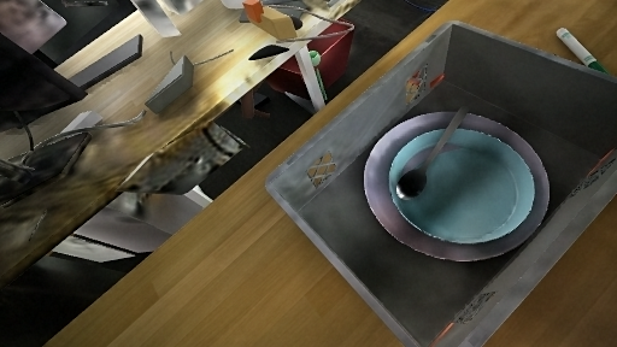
Q: Along the viewing direction, how far away is the spoon at 418,180?
A: 0.463 metres
Q: Guess how far point 460,240 is from the lens.
A: 0.401 metres
Q: Camera-to-teal plate at 491,206 range?
A: 0.417 metres
Q: Between point 209,287 and point 444,287, which is further from where the shot was taken?
A: point 209,287
Q: Can you tell how far point 360,258 is from the camera?
A: 0.438 metres
